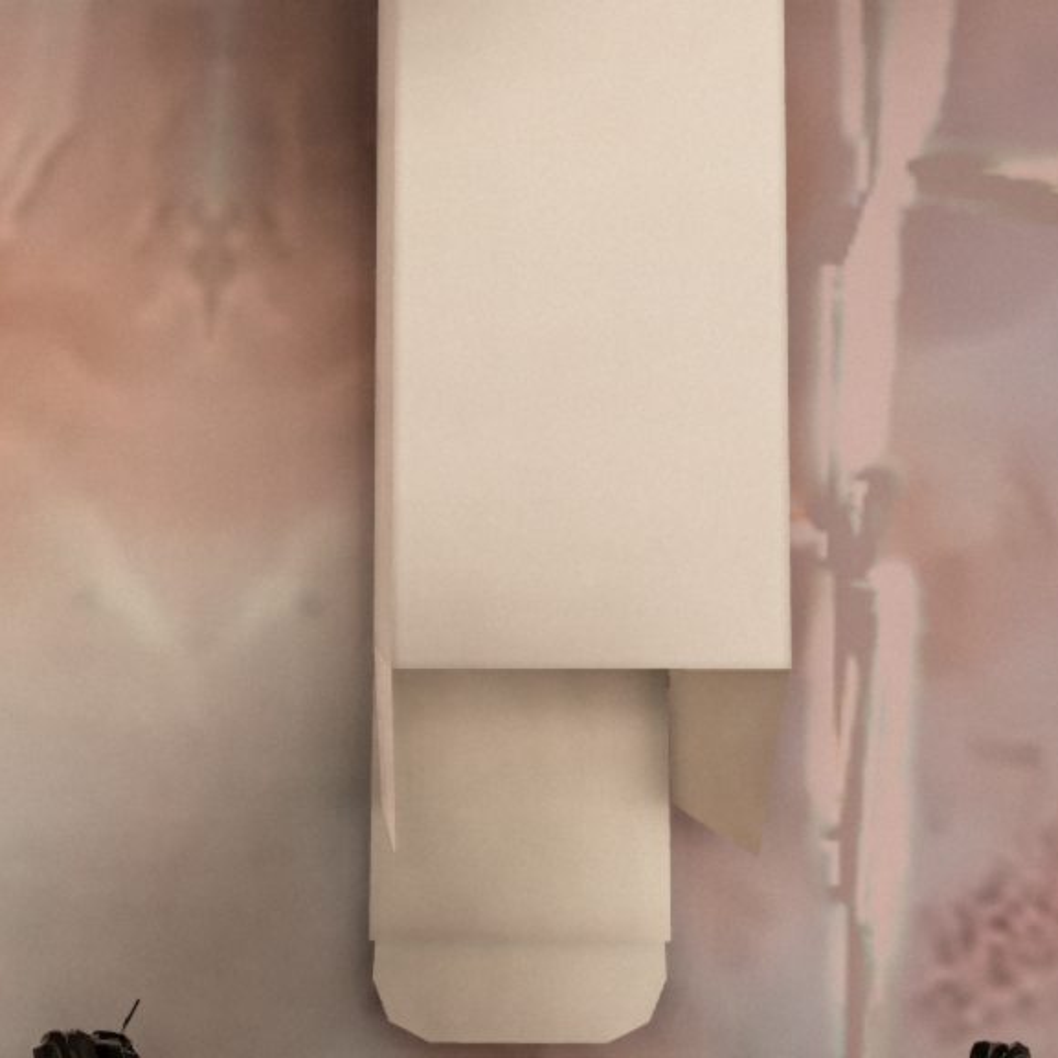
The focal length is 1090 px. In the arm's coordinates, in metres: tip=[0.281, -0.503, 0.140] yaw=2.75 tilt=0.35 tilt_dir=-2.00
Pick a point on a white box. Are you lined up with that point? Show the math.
White box: pixel (511, 836)
Where the gripper would land: (542, 905)
Gap right in the picture: about -0.005 m
Gap up in the picture: about 0.009 m
Picture right, in the arm's axes = (cos(yaw), sin(yaw)) = (cos(2.75), sin(2.75)) = (-0.924, 0.382)
Picture up, in the arm's axes = (-sin(yaw), cos(yaw)) = (-0.382, -0.924)
Move = gap right * picture right + gap up * picture up = -0.005 * (-0.924, 0.382) + 0.009 * (-0.382, -0.924) = (0.001, -0.010) m
Goal = tip + move = (0.281, -0.503) + (0.001, -0.010) = (0.282, -0.513) m
Distance to move = sqrt(0.001^2 + (-0.010)^2) = 0.010 m
Lined up (within 0.02 m)? 0.010 < 0.02, so yes
